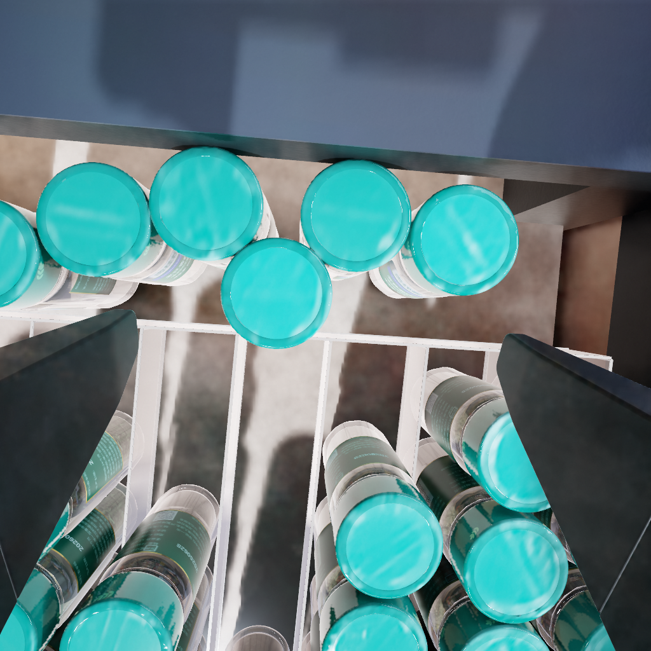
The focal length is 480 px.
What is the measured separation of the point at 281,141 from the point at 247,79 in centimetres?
2.2

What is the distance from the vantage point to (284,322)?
177mm

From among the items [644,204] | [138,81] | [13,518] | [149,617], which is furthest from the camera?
[644,204]

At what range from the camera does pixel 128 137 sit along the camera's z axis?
0.558ft

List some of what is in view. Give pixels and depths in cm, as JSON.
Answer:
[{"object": "green topped spice jar", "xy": [274, 280], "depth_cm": 17.6}]

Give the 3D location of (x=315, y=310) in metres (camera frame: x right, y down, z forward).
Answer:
(-0.004, -0.006, 0.177)

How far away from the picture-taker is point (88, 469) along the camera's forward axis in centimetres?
21.4

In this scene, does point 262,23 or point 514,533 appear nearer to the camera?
point 262,23

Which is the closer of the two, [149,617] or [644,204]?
[149,617]

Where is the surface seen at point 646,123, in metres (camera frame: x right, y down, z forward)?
(0.111, -0.070, 0.165)

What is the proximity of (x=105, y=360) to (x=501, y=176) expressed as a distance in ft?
0.520

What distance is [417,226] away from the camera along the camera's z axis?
0.579ft

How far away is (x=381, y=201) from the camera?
0.176 m

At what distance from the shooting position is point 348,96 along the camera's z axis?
159 millimetres

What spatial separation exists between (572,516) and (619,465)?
0.055ft

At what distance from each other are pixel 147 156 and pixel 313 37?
6.45 inches

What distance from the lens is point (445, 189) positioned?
0.177 meters

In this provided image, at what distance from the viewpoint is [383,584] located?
0.594 ft
